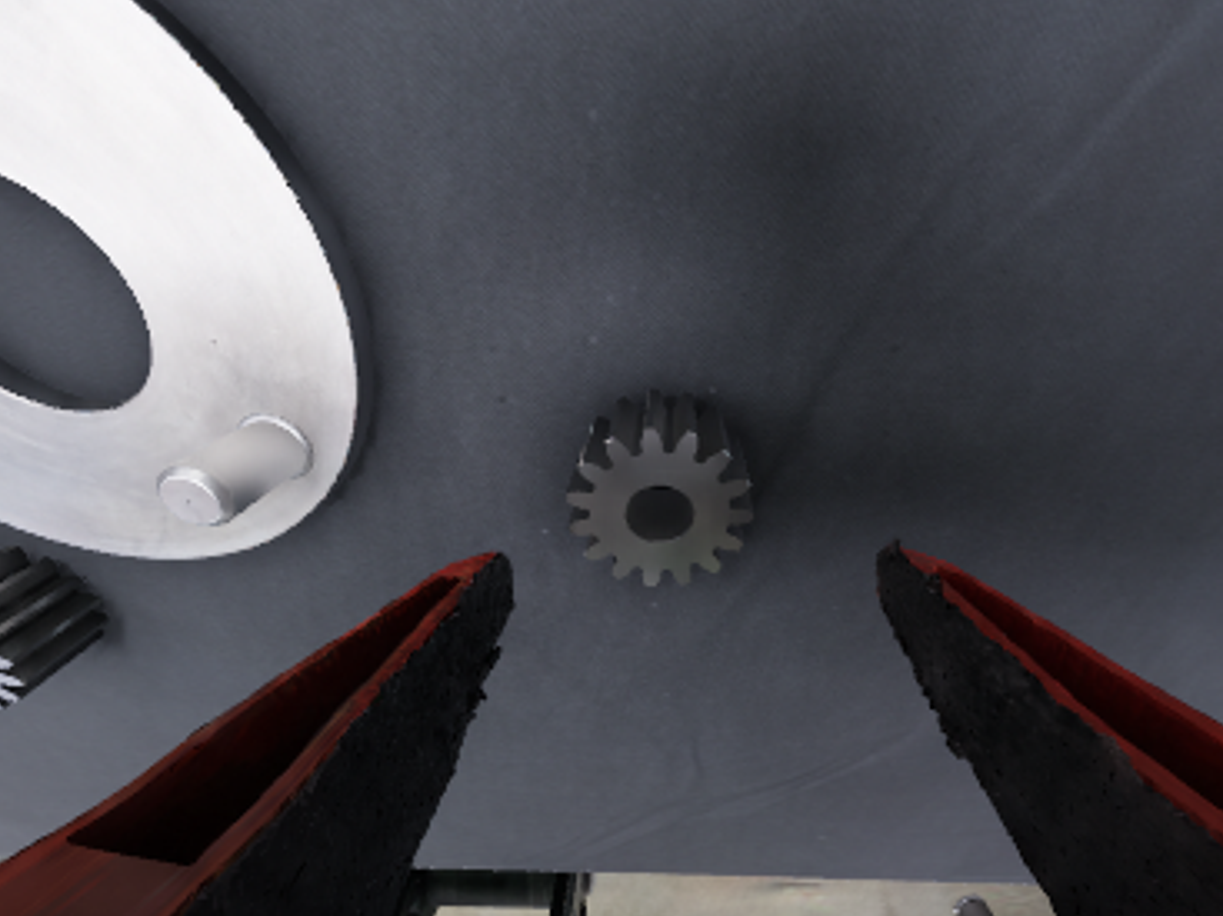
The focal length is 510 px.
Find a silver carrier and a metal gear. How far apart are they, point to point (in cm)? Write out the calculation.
Silver carrier: pixel (14, 88), depth ≈ 9.0 cm
Metal gear: pixel (708, 521), depth ≈ 11.5 cm
Difference across the image ≈ 14.7 cm
Depth difference = 11.5 - 9.0 = 2.5 cm
Total distance = sqrt(difference across the image^2 + depth difference^2) = sqrt(14.7^2 + 2.5^2) = 14.9 cm
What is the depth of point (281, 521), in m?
0.135
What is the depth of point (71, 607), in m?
0.152
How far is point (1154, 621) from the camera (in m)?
0.166
